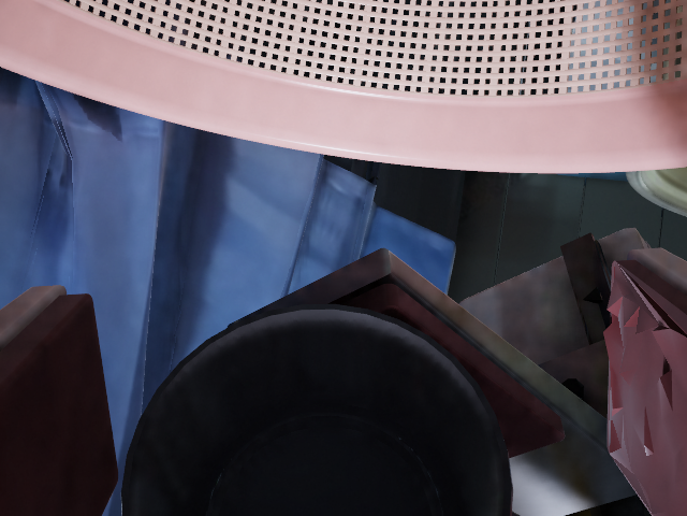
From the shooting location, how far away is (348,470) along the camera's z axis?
0.285 ft

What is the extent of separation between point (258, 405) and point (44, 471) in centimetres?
2.8

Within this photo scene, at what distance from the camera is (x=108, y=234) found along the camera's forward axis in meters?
0.42

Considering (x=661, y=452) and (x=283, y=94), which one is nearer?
(x=661, y=452)

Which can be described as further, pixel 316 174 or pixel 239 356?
pixel 316 174

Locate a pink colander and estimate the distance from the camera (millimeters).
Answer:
(656, 110), 372 millimeters

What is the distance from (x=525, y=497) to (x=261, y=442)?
2.45 inches

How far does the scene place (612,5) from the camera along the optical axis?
1.281 feet

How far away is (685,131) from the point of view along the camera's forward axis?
0.36 metres

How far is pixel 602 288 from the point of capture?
0.16m

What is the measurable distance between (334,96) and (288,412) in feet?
1.22

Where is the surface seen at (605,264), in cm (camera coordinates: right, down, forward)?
(5.5, 0.1, 16.6)

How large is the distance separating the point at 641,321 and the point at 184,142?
1.517ft

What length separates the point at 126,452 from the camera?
17.59 inches

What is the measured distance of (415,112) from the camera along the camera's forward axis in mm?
443

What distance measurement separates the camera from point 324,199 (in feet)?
2.09

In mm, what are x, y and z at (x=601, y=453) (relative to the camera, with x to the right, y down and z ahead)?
(38, 29, 119)
